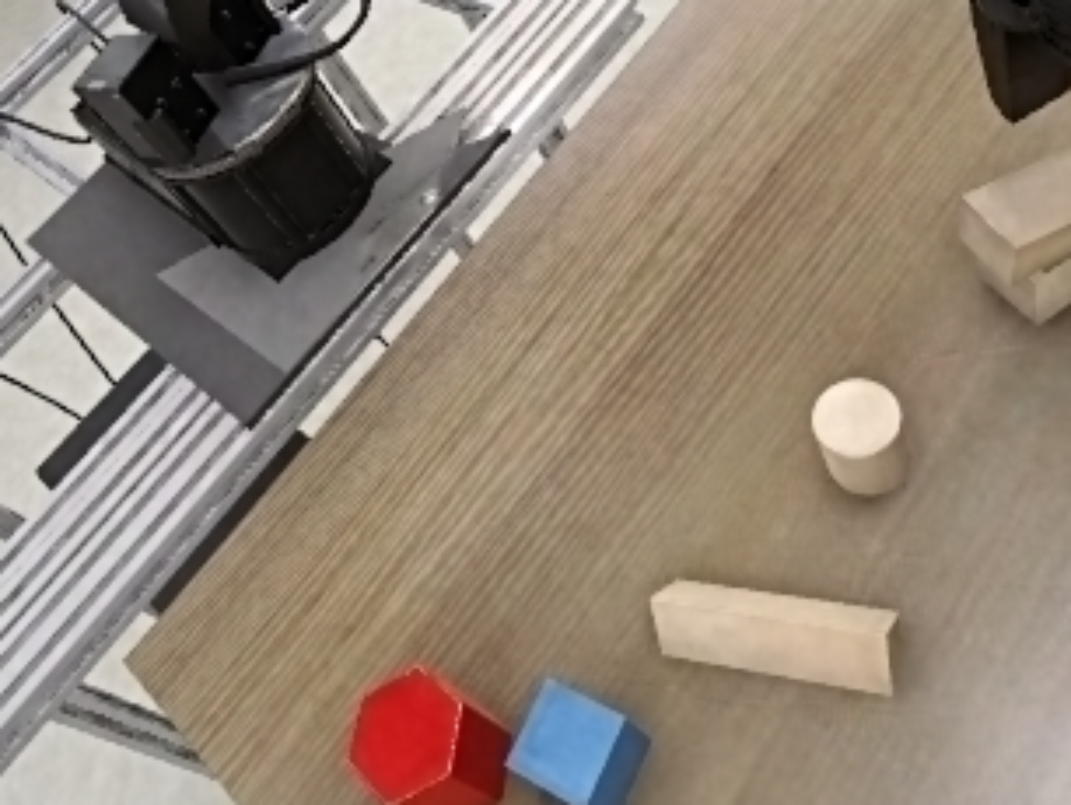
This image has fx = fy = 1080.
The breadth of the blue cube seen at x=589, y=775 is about 3.9 centimeters.
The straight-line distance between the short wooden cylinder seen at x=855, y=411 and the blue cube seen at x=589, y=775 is 14.1 centimeters.
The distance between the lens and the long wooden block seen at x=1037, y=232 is 35.4 centimeters.
